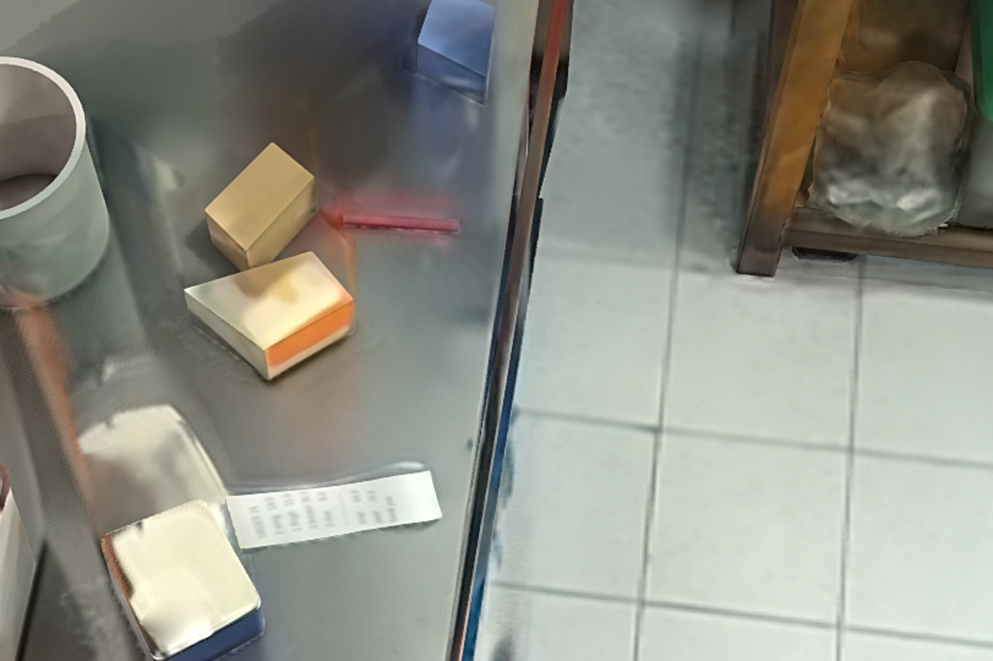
The depth of the clear bag near 861,179 is 2.76 metres.
The real width of the clear bag near 861,179 is about 0.22 metres.
The estimated depth of the tan box near 281,180 from the camera is 1.99 metres.
